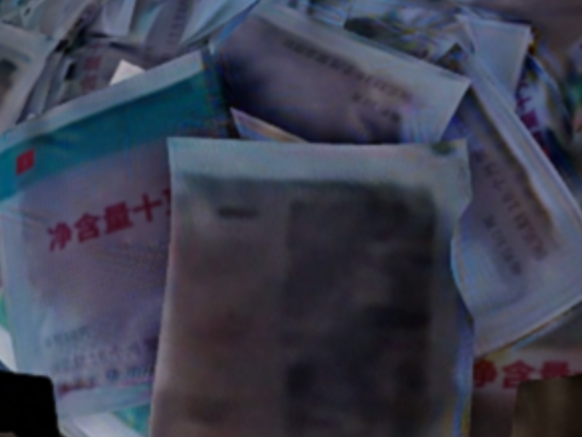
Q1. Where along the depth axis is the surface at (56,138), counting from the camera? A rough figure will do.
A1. About 16 cm

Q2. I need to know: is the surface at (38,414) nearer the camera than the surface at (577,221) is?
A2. Yes

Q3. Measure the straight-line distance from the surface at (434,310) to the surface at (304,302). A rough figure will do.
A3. About 3 cm

